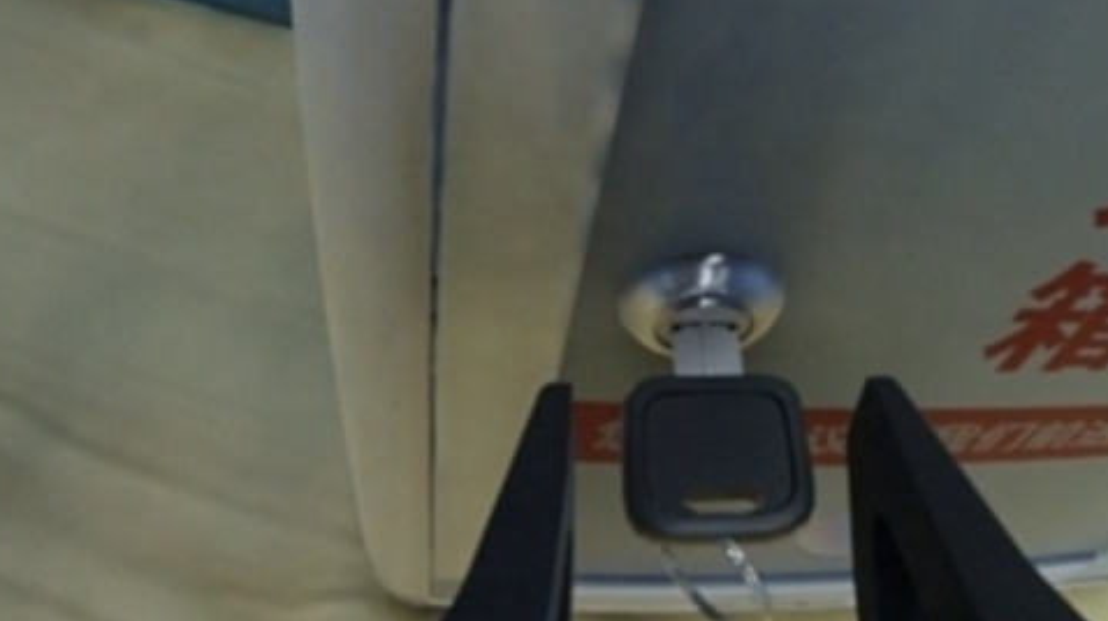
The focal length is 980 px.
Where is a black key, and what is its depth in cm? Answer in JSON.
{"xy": [715, 443], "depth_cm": 10.7}
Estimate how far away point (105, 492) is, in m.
0.224
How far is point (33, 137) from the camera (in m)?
0.293
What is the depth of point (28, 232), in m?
0.269
